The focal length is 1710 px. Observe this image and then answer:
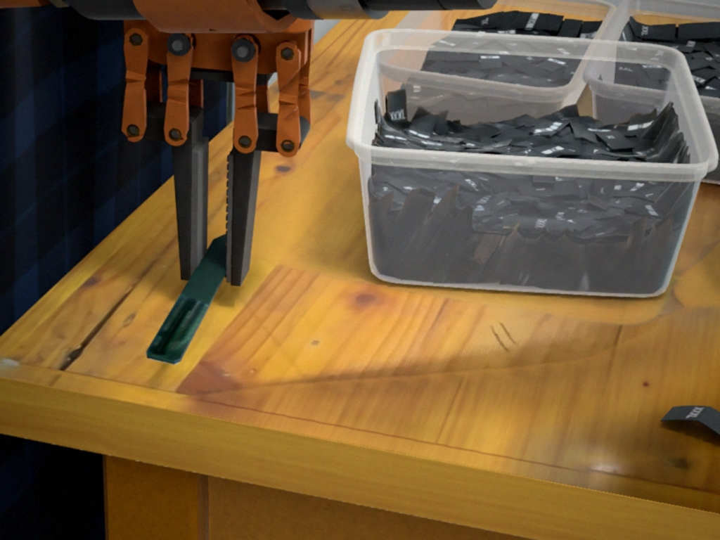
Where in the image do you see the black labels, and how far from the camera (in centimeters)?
(551, 124), 91.6 centimeters

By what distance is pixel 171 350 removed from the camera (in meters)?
0.71

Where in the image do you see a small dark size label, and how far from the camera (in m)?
(702, 411), 0.710 m

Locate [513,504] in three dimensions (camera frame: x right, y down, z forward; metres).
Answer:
(0.062, 0.094, 0.685)

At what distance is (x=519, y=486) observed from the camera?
2.234 feet

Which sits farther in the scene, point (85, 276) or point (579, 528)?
point (85, 276)

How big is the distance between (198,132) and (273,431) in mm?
149

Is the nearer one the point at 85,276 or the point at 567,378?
the point at 567,378

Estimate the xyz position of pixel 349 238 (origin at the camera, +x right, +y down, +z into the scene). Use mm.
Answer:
(-5, -16, 863)

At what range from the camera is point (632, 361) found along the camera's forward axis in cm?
76.3

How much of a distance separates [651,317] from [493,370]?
95 millimetres

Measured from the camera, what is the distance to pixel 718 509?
663mm

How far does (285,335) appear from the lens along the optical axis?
77.1 cm

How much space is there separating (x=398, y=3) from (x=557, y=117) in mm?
531

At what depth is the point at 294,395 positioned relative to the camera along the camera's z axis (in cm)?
72.6

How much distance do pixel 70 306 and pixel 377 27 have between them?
0.43 meters

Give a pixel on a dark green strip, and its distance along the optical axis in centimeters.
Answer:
(174, 330), 72.8 centimeters

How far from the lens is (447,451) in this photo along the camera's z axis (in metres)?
0.69

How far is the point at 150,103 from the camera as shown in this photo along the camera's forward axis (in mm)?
773

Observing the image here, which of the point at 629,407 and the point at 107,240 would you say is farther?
the point at 107,240

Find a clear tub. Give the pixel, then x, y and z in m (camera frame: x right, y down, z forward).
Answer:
(535, 219), at (0.081, -0.024, 0.790)
